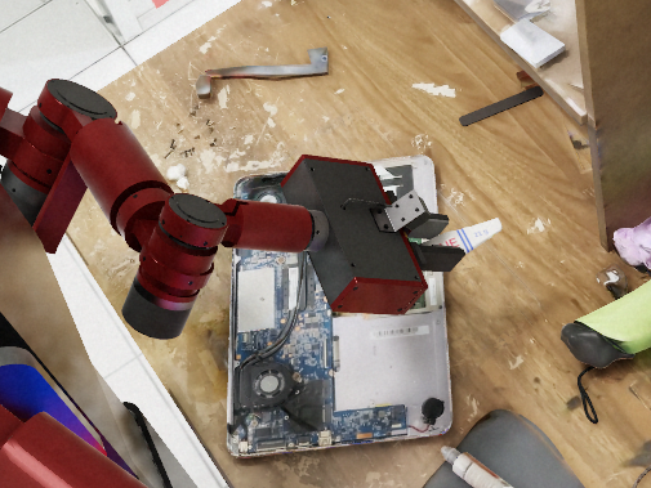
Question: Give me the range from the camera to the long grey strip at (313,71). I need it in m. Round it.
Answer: 1.7 metres

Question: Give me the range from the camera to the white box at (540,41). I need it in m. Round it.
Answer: 1.4 metres

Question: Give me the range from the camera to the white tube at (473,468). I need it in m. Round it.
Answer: 1.4 metres

